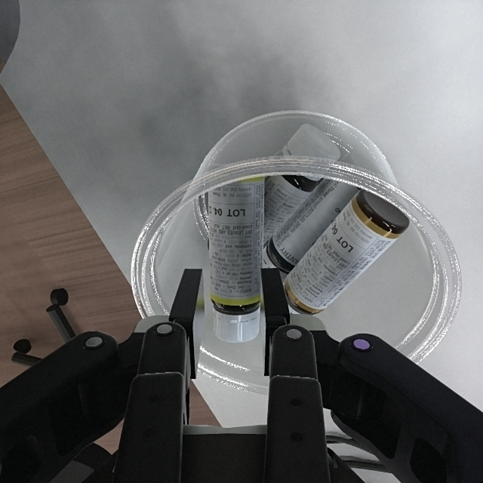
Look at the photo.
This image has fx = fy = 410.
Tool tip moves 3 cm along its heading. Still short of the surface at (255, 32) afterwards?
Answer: yes
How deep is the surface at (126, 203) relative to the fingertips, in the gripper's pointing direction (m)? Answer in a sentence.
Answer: For the fingertips to be even with the surface at (126, 203), the arm must advance 0.070 m.
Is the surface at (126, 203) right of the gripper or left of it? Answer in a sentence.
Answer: To bring the tool in line with the surface at (126, 203), nudge it left.
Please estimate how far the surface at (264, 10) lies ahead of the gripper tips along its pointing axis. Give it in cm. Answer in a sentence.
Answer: The approach depth from the fingertips to the surface at (264, 10) is about 3.9 cm.
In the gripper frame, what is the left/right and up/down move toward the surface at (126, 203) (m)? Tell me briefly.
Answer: It's 0.059 m left and 0.015 m up.
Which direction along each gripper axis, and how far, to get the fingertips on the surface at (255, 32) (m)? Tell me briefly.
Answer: Go 0.009 m right, 0.096 m up and 0.041 m forward.
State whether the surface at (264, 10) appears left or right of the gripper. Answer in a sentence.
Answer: Relative to the gripper, the surface at (264, 10) is on the right.
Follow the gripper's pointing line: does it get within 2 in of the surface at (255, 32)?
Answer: no
